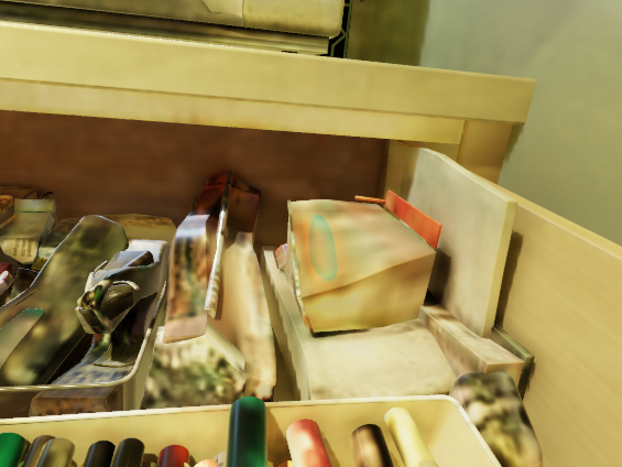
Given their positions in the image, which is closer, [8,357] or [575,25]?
[8,357]

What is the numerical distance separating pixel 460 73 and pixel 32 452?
1.085 ft

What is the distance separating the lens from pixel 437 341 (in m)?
0.28

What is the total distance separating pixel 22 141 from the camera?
0.42 m

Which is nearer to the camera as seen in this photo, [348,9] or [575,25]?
[575,25]

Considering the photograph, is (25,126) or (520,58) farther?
(25,126)

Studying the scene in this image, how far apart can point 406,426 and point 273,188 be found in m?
0.32

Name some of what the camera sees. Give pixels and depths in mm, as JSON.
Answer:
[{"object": "beige block", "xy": [347, 247], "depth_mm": 301}, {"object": "teal marker", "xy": [247, 448], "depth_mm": 170}]

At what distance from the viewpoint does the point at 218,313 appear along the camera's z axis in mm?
244

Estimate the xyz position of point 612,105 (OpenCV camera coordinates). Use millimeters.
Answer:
(178, -76, 259)

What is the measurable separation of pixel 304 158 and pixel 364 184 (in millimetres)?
75

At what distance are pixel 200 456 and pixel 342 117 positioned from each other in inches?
9.50

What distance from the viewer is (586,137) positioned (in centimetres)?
27.8

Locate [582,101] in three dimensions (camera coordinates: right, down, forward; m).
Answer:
(0.174, -0.084, 0.281)

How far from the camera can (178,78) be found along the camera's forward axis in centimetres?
28.6

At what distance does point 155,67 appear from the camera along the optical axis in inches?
11.08

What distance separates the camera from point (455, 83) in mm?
317

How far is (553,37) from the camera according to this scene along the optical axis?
1.017 ft
